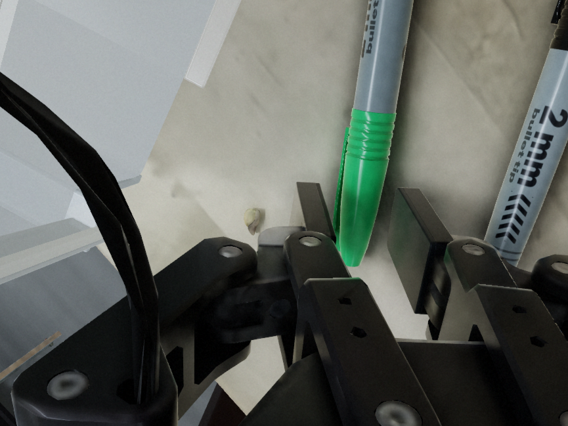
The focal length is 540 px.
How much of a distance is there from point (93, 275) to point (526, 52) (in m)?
1.278

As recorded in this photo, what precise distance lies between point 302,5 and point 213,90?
3.9 cm

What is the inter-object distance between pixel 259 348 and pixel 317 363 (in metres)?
0.117

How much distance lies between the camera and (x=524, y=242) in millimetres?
166

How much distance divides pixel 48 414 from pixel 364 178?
115mm

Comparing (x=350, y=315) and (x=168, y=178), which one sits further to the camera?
(x=168, y=178)

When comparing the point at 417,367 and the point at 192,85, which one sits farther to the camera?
the point at 192,85

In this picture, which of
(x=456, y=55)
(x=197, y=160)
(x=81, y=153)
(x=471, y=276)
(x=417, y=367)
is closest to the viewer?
(x=81, y=153)

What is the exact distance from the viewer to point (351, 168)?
0.546ft

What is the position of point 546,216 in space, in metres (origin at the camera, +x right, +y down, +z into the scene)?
(0.082, 0.001, 0.172)

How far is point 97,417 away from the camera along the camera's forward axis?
74mm

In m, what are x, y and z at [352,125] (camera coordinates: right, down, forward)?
(0.021, -0.026, 0.164)

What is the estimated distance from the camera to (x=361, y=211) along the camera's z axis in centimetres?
16.9

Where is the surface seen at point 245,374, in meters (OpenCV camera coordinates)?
(-0.015, 0.062, 0.208)

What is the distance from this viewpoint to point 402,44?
0.510 ft

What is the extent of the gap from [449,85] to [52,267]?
4.334 ft

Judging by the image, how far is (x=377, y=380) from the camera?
78 millimetres

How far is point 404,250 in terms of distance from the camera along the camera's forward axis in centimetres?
15.6

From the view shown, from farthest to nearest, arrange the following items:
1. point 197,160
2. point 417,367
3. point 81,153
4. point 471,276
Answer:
point 197,160 > point 471,276 > point 417,367 > point 81,153

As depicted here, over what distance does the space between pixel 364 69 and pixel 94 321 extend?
0.106 meters

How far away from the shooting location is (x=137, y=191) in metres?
0.194

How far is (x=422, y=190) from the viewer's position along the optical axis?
6.95 inches
